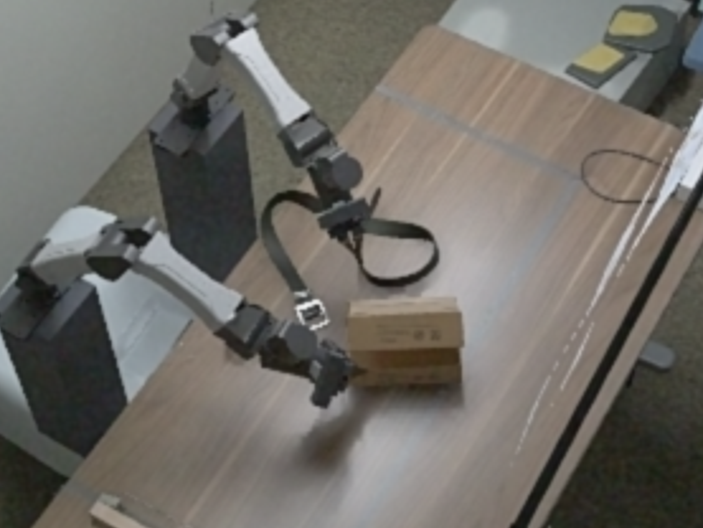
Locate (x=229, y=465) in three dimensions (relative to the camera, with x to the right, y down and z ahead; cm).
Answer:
(-21.0, 34.8, 261.6)

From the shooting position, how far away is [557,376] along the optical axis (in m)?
2.70

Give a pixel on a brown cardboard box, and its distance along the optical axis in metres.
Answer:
(430,343), 2.589 metres

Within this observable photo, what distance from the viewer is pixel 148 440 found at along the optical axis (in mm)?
2646

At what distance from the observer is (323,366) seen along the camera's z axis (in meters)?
2.47

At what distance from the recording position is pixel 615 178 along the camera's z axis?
116.13 inches

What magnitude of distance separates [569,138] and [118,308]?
108.8cm

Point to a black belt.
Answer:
(267,234)

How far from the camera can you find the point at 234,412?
267.4cm

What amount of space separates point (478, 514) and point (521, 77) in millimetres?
982

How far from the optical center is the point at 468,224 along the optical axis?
2894 mm

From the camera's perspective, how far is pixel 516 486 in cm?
258.6

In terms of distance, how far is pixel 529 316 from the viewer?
9.108 feet

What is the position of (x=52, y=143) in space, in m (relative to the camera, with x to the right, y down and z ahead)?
(-0.749, -0.302, 3.755)
